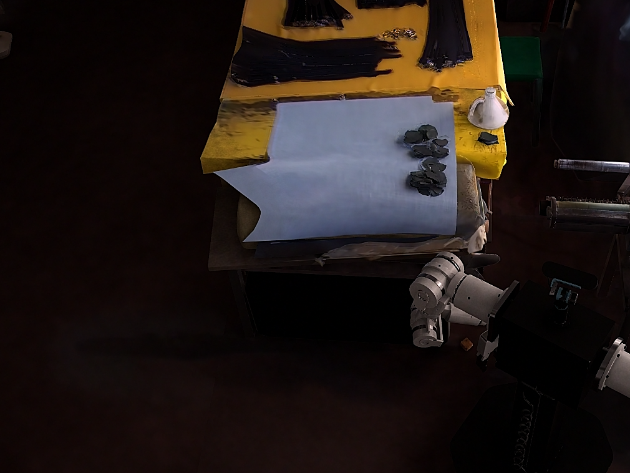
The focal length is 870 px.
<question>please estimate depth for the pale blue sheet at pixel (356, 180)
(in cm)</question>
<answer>around 334 cm</answer>
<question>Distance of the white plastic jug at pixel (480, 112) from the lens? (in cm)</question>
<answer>around 348 cm</answer>
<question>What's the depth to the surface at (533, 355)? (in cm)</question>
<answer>around 262 cm</answer>
